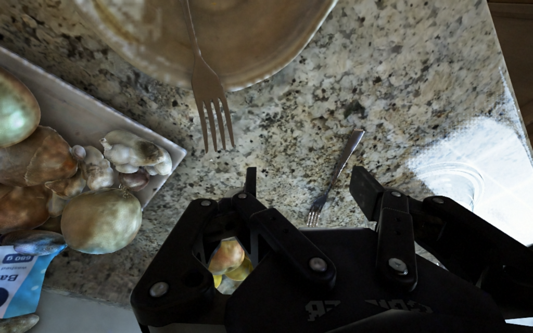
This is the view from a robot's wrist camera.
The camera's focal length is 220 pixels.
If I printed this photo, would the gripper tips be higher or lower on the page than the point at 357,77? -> lower
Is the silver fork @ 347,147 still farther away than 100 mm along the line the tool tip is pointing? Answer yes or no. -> yes
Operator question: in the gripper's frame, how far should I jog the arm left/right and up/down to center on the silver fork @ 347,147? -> right by 97 mm, down by 36 mm
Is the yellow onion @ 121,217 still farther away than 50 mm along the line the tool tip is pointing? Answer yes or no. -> yes
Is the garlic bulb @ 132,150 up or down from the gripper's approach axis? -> down
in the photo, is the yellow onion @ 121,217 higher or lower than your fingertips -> lower
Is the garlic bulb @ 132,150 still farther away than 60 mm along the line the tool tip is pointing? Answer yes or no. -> yes
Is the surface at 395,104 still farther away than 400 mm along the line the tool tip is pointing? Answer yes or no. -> no
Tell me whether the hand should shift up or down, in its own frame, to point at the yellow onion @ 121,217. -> down
